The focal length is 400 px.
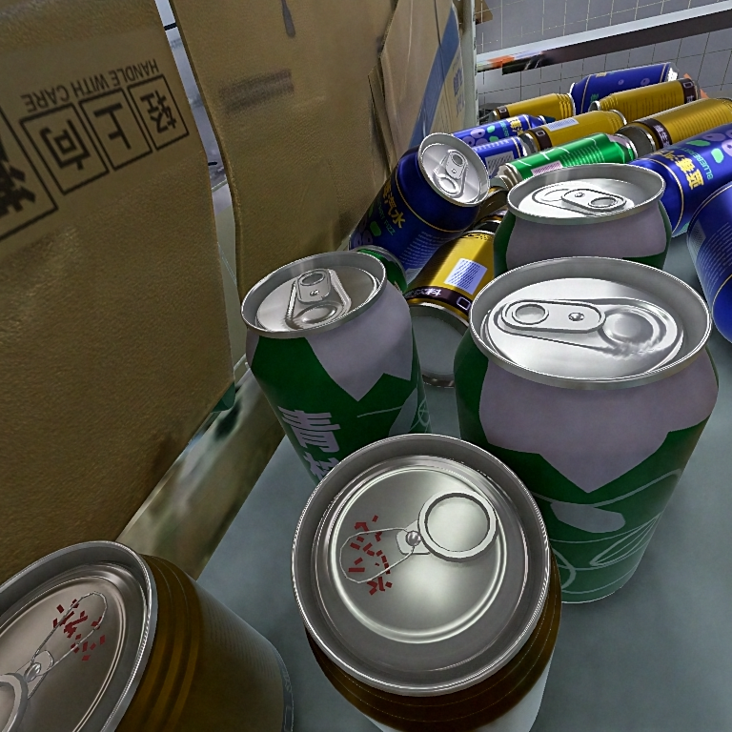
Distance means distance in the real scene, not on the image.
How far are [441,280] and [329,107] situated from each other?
14.5cm

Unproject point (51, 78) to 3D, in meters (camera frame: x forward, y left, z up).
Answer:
(0.119, 0.093, 0.085)

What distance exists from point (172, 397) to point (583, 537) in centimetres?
16.4

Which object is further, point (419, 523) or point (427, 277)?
point (427, 277)

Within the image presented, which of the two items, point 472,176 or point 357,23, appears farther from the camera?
point 357,23

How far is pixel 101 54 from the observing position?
0.426 feet

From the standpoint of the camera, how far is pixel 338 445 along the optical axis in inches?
5.96

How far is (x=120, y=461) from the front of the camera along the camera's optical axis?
6.29 inches

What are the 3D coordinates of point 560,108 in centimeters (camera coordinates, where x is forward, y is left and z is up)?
(48.6, -23.6, 31.2)

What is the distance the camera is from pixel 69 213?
12.8cm

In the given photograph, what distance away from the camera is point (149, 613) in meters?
0.093

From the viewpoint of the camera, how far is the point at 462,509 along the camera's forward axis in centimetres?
9.9

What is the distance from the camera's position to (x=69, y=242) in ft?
0.423

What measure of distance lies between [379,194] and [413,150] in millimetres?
38

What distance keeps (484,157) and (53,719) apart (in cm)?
45.0

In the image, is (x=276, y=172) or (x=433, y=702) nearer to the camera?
(x=433, y=702)

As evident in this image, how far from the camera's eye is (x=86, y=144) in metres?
0.130

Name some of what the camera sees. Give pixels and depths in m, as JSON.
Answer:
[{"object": "standing green can", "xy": [304, 332], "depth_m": 0.124}, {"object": "standing gold can", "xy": [406, 548], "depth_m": 0.094}]
